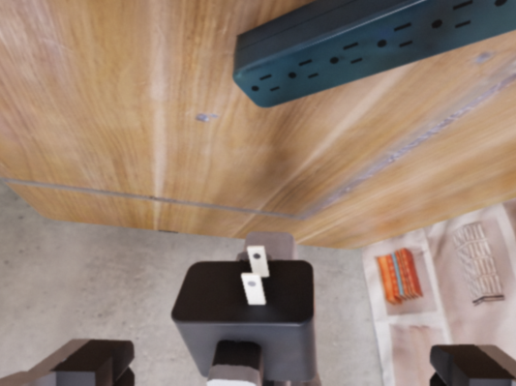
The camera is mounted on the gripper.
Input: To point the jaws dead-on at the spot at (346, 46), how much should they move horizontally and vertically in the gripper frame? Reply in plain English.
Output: The alignment correction needed for the spot at (346, 46) in the gripper frame is 1.5 inches to the right and 5.1 inches up.
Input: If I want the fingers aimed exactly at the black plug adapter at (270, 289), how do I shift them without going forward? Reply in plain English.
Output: It needs 0.2 inches to the left and 0.3 inches up.
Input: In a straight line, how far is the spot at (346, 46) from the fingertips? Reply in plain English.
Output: Something like 6.7 inches.
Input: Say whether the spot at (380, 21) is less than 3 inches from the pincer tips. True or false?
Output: False
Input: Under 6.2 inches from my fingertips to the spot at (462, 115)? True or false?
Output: False
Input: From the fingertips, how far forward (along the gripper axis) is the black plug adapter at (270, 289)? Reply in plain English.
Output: 1.4 inches.
